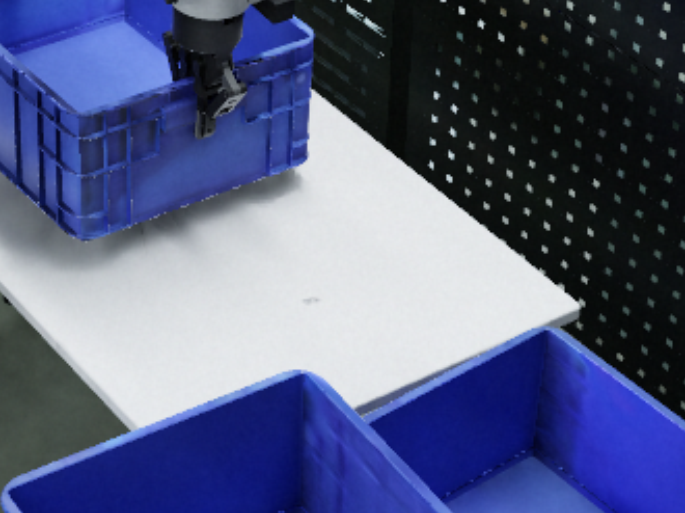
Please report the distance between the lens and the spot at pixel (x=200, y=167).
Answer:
approx. 2.63 m
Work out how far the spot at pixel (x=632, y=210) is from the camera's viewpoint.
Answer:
approx. 2.95 m
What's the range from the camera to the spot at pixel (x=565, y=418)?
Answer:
approx. 2.50 m
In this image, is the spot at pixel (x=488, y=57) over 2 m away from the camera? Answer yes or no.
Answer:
yes
